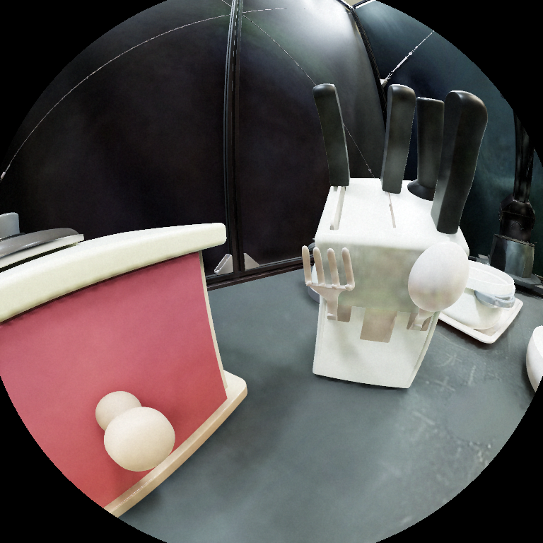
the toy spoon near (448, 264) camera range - 5 centimeters
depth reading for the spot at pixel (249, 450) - 8 centimeters
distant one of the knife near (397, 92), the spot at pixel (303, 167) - the spot at pixel (303, 167)
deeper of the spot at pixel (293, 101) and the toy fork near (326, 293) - the spot at pixel (293, 101)
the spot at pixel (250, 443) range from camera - 8 centimeters
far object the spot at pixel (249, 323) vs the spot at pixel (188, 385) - the spot at pixel (249, 323)
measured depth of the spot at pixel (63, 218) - 17 centimeters
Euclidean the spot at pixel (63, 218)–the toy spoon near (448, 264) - 39 centimeters
